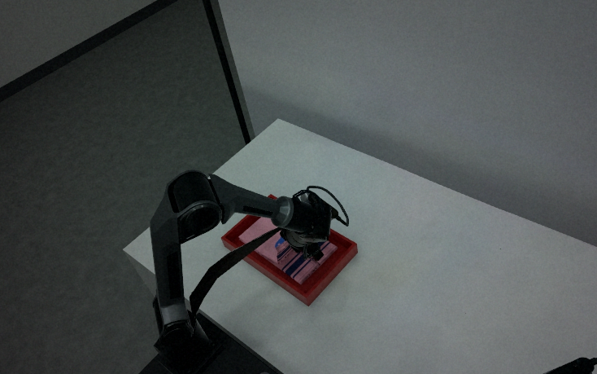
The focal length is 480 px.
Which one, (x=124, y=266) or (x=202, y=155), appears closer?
(x=124, y=266)

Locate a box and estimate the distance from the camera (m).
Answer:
(339, 261), 1.173 m

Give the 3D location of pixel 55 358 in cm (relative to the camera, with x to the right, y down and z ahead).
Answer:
(-101.7, 71.9, 199.7)

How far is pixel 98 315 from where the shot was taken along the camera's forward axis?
2117 millimetres

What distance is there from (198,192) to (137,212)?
6.353ft

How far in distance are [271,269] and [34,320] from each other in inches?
59.07

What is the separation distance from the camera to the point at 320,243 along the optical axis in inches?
49.38

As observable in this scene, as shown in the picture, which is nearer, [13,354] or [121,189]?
[13,354]

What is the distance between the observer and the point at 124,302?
84.43 inches

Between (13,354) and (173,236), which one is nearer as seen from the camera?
(173,236)

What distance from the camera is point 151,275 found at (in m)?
1.314

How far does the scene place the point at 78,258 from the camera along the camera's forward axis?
7.789ft

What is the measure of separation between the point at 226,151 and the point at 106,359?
4.242 feet

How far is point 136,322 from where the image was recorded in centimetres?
206.2

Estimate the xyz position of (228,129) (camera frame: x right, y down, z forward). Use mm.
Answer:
(-433, -356, 2938)

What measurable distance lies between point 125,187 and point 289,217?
2.099 metres

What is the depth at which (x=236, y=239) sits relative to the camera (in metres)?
1.318

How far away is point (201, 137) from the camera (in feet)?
9.586
